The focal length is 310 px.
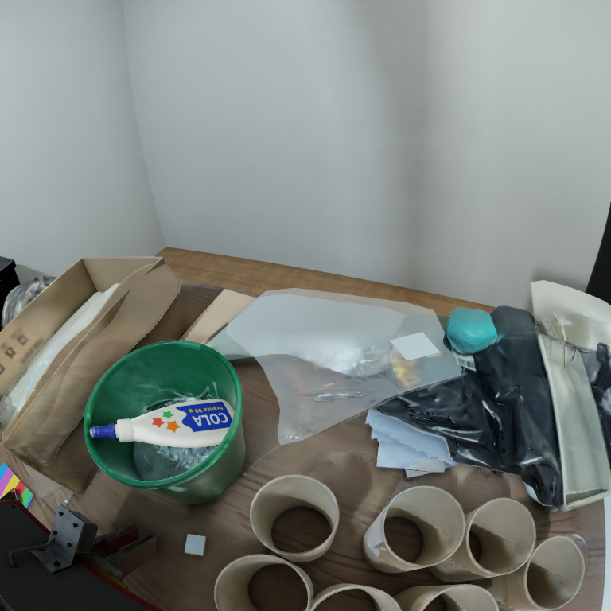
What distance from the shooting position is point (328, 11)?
0.96 metres

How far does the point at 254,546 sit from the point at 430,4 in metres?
1.74

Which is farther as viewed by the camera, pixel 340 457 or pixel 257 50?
pixel 257 50

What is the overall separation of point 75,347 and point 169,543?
222mm

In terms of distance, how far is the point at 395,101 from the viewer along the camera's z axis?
3.807 feet

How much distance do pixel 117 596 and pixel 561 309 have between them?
52.1 centimetres

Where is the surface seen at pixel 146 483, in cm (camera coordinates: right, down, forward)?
(-11.7, 13.1, 17.8)

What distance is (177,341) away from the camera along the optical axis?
295 mm

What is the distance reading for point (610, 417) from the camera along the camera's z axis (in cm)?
24.7

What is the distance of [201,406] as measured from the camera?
29.0 centimetres

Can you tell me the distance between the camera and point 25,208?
3.717 ft

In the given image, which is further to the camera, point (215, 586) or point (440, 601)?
point (440, 601)

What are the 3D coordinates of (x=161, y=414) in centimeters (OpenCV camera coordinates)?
(-13.7, 10.4, 25.7)

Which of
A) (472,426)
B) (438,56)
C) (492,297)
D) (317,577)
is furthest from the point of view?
(492,297)

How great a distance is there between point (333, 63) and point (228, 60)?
1.956 ft

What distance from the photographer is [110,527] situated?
220 millimetres

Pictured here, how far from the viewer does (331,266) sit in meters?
1.88
